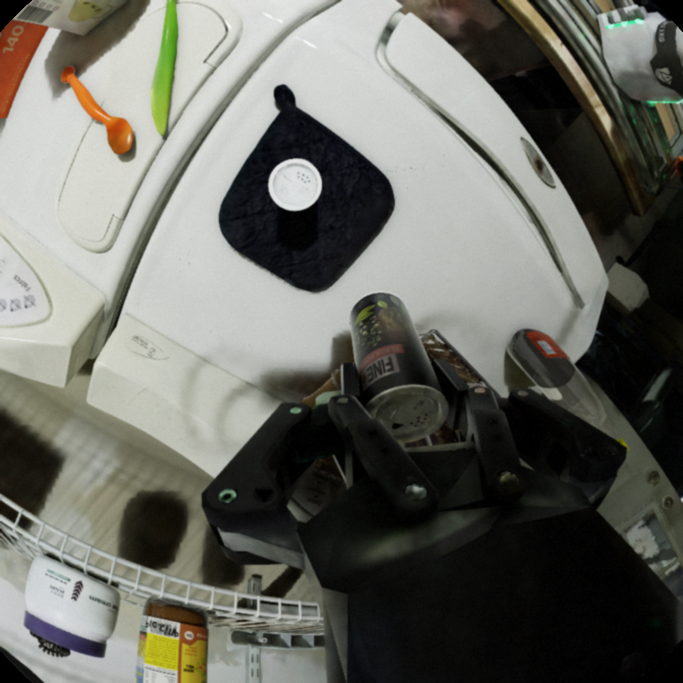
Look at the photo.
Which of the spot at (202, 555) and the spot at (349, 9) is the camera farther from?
That's the spot at (202, 555).
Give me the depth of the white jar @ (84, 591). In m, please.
It's about 0.154 m away.
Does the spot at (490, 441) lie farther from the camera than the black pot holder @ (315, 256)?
no
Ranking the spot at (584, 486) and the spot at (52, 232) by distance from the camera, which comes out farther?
The spot at (52, 232) is more distant.
